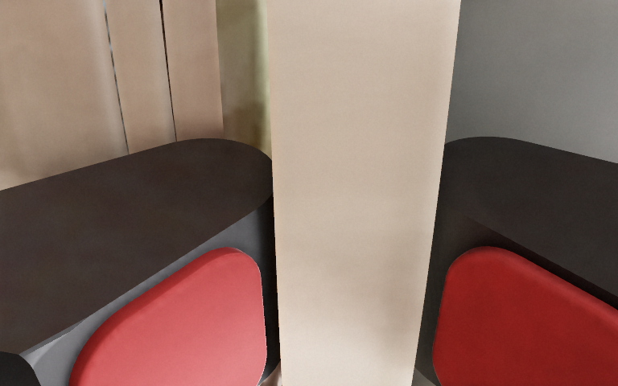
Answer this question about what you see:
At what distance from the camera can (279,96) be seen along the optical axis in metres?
0.069

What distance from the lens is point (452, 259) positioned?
0.269 feet

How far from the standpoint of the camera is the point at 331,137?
0.071m

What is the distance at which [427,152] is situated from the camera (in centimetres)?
7.2

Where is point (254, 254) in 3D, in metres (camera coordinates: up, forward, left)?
(-0.009, 0.082, 0.008)

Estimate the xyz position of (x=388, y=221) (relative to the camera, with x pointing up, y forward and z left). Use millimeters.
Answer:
(-4, 77, -11)

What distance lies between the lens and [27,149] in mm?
122

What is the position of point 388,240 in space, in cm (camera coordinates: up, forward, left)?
(-0.7, 7.9, -1.1)

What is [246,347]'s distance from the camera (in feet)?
0.281

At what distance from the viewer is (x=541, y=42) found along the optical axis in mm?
157

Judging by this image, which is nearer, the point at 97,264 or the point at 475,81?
the point at 97,264

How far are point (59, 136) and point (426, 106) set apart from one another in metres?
0.086

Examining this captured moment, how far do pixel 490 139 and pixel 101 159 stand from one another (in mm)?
82

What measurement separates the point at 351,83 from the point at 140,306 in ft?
0.122

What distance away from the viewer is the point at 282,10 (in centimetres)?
6.4

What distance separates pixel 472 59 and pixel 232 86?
0.080 metres

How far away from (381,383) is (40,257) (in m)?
0.058

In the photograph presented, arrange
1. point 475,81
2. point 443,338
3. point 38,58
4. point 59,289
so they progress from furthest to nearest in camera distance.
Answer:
1. point 475,81
2. point 38,58
3. point 443,338
4. point 59,289

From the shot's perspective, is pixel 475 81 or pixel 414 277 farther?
pixel 475 81

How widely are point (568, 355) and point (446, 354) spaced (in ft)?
0.073

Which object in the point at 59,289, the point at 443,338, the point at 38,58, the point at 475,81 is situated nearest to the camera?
the point at 59,289

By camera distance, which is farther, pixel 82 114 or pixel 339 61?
pixel 82 114

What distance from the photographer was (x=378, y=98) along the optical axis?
0.225 ft
